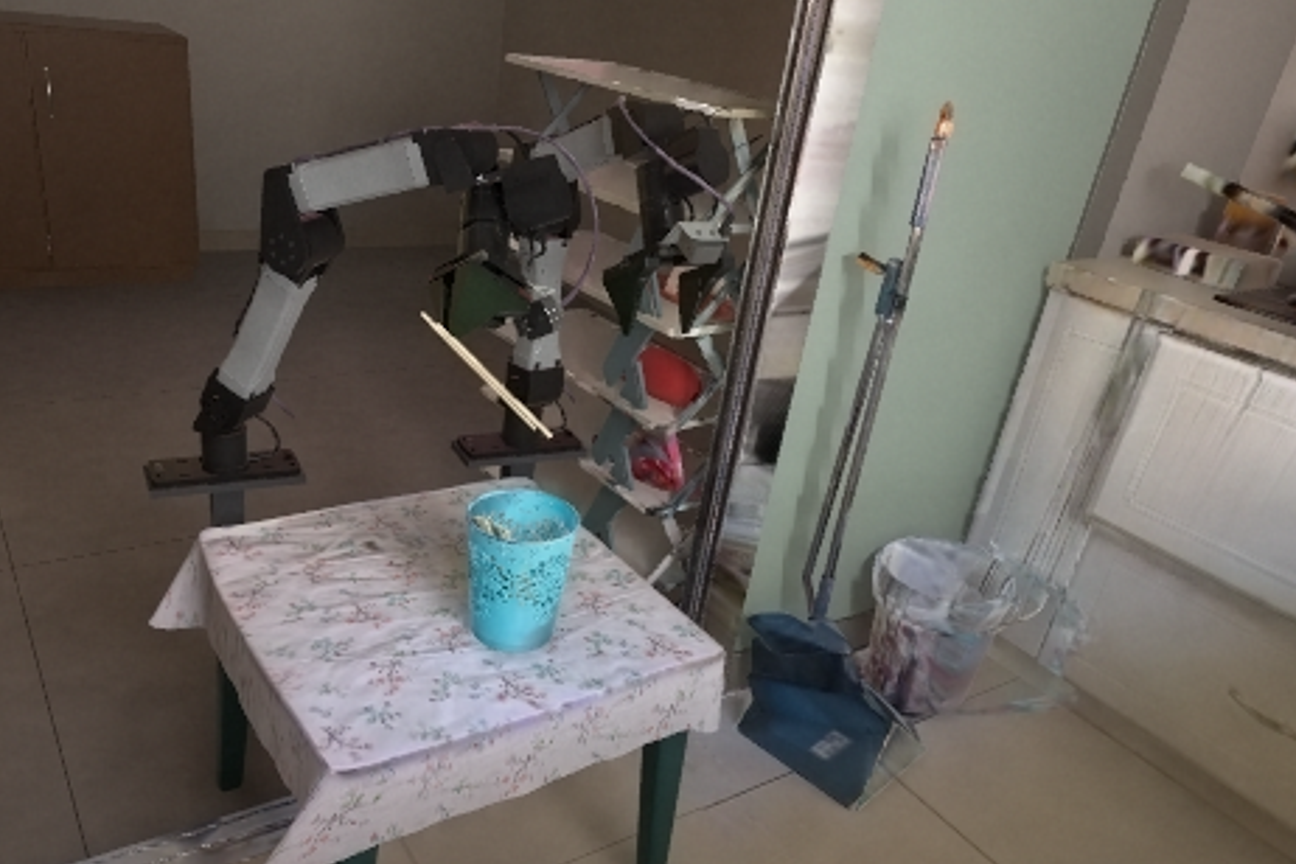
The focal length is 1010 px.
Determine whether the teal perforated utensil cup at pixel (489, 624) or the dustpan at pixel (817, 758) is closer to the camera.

The nearer one is the teal perforated utensil cup.

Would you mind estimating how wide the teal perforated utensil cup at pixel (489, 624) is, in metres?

Around 0.11 meters across.

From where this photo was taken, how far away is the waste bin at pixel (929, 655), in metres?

It's about 1.80 meters away.

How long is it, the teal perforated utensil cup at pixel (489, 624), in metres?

That's around 0.19 meters.

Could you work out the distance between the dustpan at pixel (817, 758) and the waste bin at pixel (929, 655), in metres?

Approximately 0.29 meters.

